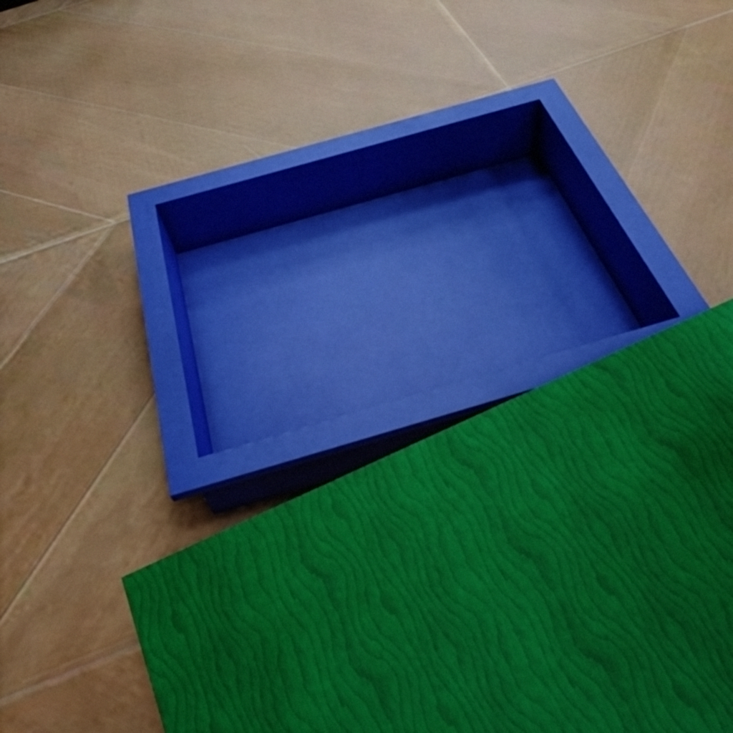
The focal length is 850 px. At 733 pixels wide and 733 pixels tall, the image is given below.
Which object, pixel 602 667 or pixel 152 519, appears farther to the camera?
pixel 152 519

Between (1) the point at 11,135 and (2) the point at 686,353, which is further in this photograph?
(1) the point at 11,135

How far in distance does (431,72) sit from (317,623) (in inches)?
23.95

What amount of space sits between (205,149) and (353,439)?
41.8 cm

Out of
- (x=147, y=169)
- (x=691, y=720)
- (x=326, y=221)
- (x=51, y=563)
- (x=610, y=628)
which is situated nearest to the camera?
(x=691, y=720)

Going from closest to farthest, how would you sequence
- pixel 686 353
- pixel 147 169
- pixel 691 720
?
1. pixel 691 720
2. pixel 686 353
3. pixel 147 169

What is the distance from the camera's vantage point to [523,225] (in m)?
0.726

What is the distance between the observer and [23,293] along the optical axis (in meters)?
0.757

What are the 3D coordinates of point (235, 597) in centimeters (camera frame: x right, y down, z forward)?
(-7.2, 12.8, 47.2)

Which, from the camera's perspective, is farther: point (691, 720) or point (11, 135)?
point (11, 135)

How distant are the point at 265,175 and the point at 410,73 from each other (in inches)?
9.82

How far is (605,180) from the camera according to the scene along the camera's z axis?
661 millimetres

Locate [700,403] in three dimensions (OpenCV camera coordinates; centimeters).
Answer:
(19.9, 2.2, 50.8)

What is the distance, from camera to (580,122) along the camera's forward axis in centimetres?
70.4

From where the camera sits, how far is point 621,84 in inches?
32.44

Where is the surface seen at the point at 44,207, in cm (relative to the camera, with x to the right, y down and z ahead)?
(-31.0, -15.3, 82.0)

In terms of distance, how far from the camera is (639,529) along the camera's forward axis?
0.467 meters

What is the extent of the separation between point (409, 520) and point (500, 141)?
402 millimetres

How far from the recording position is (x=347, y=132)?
2.729 feet

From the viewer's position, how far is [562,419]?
0.513 metres

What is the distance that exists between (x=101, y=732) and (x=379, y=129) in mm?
506

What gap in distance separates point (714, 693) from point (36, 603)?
1.410 feet

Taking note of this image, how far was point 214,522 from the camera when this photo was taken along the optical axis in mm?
603
